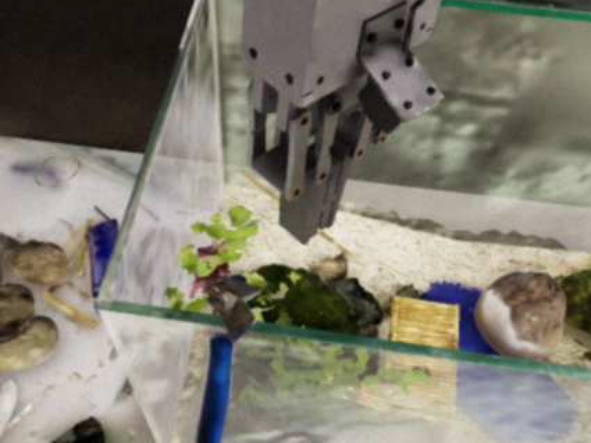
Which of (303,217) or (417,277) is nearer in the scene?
(303,217)

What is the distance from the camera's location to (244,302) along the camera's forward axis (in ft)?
0.880

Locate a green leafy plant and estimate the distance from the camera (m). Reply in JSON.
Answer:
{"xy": [198, 265], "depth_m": 0.394}

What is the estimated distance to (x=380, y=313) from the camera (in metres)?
0.536

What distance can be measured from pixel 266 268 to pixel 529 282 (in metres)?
0.217

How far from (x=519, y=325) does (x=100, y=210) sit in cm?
39.0

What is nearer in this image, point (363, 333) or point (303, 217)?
point (303, 217)

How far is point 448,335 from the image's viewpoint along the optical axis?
1.707ft

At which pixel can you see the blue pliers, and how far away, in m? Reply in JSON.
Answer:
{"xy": [210, 414], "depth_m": 0.283}

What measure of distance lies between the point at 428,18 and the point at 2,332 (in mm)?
412

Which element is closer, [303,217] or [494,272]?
[303,217]

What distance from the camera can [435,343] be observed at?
1.684 ft

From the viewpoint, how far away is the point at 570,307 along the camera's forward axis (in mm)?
561

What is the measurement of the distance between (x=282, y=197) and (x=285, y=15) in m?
0.139

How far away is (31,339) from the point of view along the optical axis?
51.9 centimetres

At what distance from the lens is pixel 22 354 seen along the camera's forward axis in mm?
516

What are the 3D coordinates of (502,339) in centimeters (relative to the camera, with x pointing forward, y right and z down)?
(53.5, 16.7, 9.6)

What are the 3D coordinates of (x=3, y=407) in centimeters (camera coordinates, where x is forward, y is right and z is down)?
(50.1, -22.9, 14.6)

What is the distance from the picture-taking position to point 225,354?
0.869ft
